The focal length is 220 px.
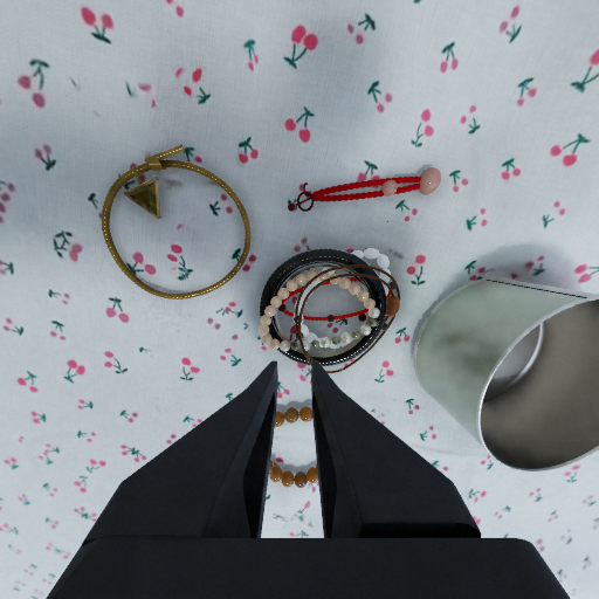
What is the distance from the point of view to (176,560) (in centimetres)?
3.1

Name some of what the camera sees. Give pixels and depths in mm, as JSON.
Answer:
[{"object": "dark coiled bangle", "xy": [330, 255], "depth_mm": 123}, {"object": "white oval bead bracelet", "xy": [380, 260], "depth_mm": 132}, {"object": "metal tin", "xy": [497, 362], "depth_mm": 98}, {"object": "red cord bracelet", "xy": [431, 181], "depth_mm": 117}, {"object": "brown cord jewelry", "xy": [391, 307], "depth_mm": 141}, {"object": "thin gold bracelet", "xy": [156, 162], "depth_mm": 106}]

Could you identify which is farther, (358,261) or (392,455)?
(358,261)

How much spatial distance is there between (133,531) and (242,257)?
0.11 m

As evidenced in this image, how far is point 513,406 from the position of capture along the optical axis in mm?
158

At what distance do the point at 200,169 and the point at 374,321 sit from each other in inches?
5.02

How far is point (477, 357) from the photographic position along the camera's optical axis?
0.352 feet

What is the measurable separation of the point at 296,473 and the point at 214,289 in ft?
0.53

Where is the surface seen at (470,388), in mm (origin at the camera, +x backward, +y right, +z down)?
(-108, 85, 44)

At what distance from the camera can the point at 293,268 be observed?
0.13m

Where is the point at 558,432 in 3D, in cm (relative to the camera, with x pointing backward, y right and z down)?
(-13.4, 15.9, 8.2)

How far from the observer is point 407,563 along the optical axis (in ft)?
0.10

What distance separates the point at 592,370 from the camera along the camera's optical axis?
0.13 metres

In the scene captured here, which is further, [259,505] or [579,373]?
[579,373]

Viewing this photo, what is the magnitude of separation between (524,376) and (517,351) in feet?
0.08

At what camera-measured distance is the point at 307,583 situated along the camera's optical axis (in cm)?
3.0

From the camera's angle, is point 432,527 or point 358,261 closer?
point 432,527

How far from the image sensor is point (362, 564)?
0.03m
